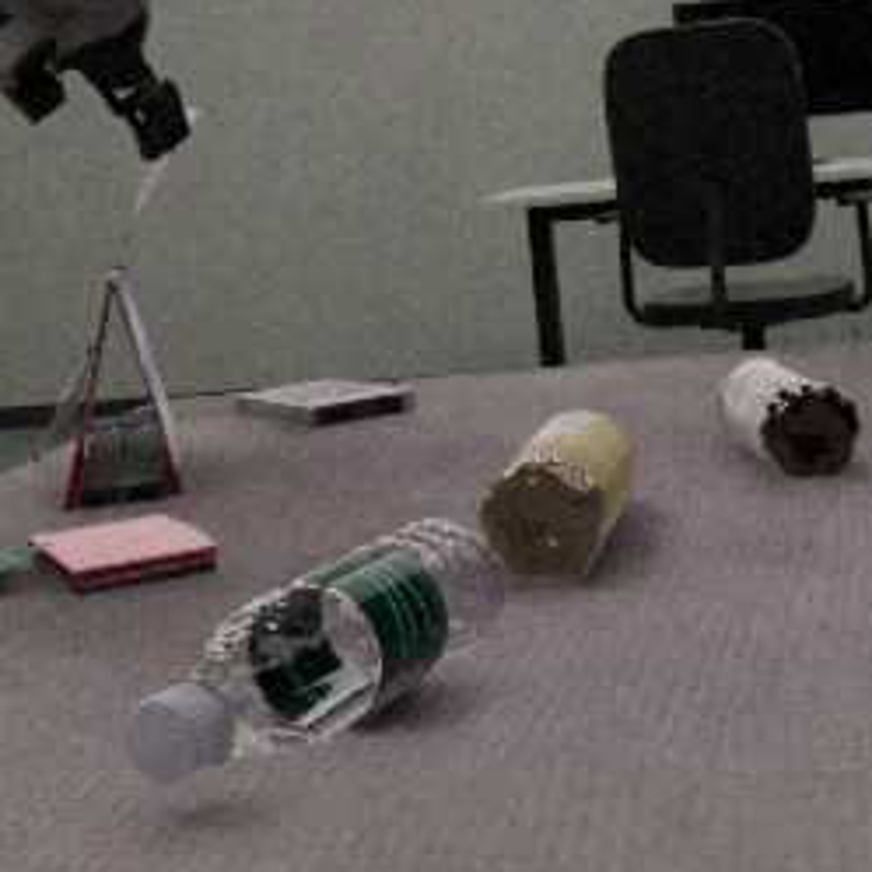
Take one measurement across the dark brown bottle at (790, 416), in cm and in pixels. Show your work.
Physical span: about 5.5 cm
Opposite edges: (761, 455), (817, 382)
Span in the image = sqrt((817 - 761)^2 + (455 - 382)^2) = 92 px
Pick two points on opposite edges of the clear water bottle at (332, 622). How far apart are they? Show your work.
Physical span: about 5.8 cm
Opposite edges: (306, 574), (378, 707)
Span in the image = sqrt((378 - 306)^2 + (707 - 574)^2) = 151 px
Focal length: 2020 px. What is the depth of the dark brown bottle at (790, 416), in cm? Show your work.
Depth = focal length * physical span / span in the image = 2020 * 5.5 / 92 = 120.8 cm
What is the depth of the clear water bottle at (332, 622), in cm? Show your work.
Depth = focal length * physical span / span in the image = 2020 * 5.8 / 151 = 77.6 cm
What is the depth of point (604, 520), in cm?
99.5
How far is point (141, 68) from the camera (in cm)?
128.5
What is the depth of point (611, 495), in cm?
102.4
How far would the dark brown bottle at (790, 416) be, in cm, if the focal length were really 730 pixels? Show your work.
Depth = focal length * physical span / span in the image = 730 * 5.5 / 92 = 43.6 cm
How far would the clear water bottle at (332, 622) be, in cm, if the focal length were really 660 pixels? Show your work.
Depth = focal length * physical span / span in the image = 660 * 5.8 / 151 = 25.4 cm
